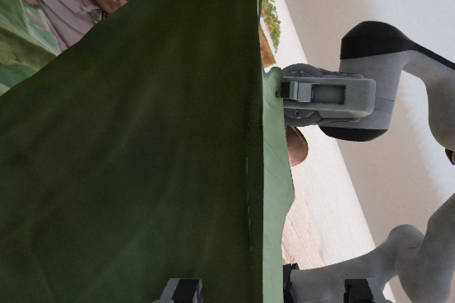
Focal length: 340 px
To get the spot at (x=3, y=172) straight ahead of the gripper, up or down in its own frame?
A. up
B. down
A
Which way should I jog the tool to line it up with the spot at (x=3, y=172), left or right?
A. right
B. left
B
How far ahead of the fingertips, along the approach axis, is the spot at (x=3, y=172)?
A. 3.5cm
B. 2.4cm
B
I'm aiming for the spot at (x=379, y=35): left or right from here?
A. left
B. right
B
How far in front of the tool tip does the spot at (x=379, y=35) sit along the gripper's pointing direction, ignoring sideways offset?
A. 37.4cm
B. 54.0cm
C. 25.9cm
A
